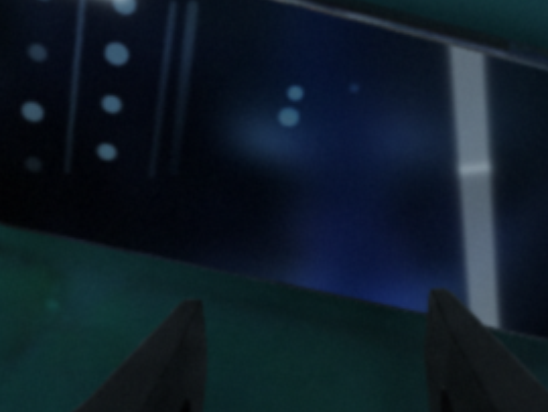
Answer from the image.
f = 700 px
How far apart are the point at column 252, row 120 and the point at column 151, row 250 in real space, point to point? Answer: 4.6 centimeters
Is the point at column 199, row 390 further away from the camera than the point at column 193, row 291? Answer yes or no. Answer: no
in the picture how much farther away the point at column 5, row 305 is than the point at column 415, row 47 Answer: 6.4 centimeters
What is the distance between the camera and the point at column 252, row 120? Answer: 16.4 centimeters
What is the depth value of the black phone near column 305, row 116? Answer: 16.2 centimeters
what is distance of the point at column 151, row 250 to the camera Answer: 18.6 centimeters
From this vantage point, how far off is the point at column 266, row 141? Answer: 16.6 centimeters
If you stretched a string from the black phone near column 305, row 116 straight to the point at column 266, row 141, how long would it be? Answer: 1.1 centimeters
